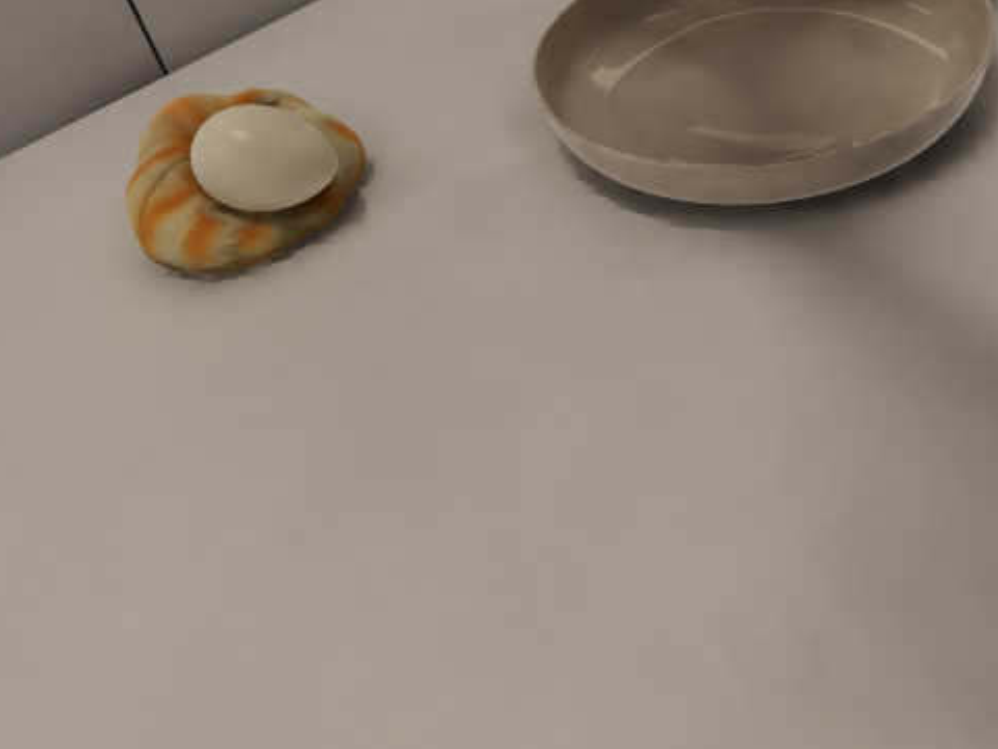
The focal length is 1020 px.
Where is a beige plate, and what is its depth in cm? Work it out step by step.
Location: (664, 106)
Endpoints: (535, 96), (995, 39)
Apparent span = sqrt((995 - 535)^2 + (96 - 39)^2) = 464 px
Actual span: about 21.0 cm
Depth = focal length * actual span / apparent span = 1020 * 21.0 / 464 = 46.2 cm
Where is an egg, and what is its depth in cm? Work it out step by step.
Location: (239, 144)
Endpoints: (191, 157), (336, 157)
Apparent span = 336 - 191 = 145 px
Actual span: about 6.0 cm
Depth = focal length * actual span / apparent span = 1020 * 6.0 / 145 = 42.2 cm
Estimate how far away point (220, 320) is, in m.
0.428
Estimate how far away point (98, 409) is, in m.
0.399
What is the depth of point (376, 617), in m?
0.306
